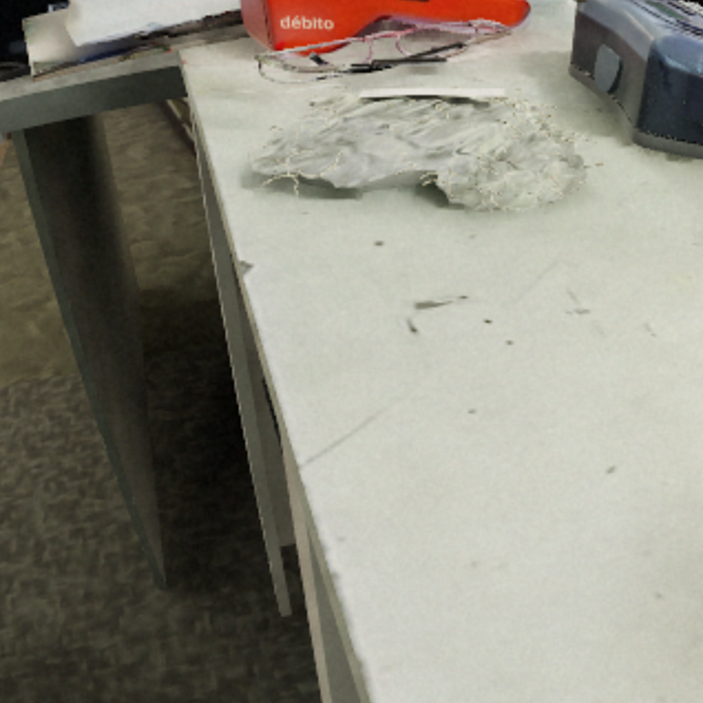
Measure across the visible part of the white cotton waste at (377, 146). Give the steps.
Physical span: about 13.3 cm
Edges: (267, 141), (583, 158)
Apparent span = sqrt((583 - 267)^2 + (158 - 141)^2) = 316 px
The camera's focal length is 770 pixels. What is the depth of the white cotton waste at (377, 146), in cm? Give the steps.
Distance from the camera = focal length * physical span / apparent span = 770 * 13.3 / 316 = 32.4 cm
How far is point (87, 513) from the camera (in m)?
1.710
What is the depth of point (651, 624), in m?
0.147
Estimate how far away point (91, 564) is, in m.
1.590
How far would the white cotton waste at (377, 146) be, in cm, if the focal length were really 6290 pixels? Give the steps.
Distance from the camera = focal length * physical span / apparent span = 6290 * 13.3 / 316 = 264.7 cm
